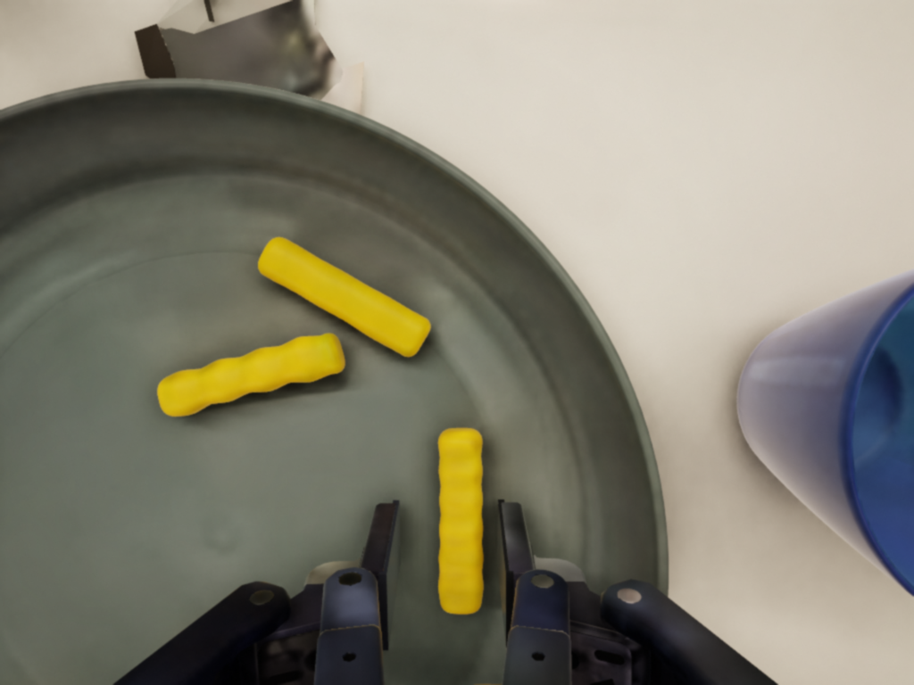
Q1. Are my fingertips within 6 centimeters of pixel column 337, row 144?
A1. no

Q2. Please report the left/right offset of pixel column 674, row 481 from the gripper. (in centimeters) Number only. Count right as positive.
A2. 7.0

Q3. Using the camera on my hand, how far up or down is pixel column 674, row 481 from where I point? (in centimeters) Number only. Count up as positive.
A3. 1.1

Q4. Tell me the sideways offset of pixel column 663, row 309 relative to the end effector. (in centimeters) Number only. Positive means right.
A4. 6.7

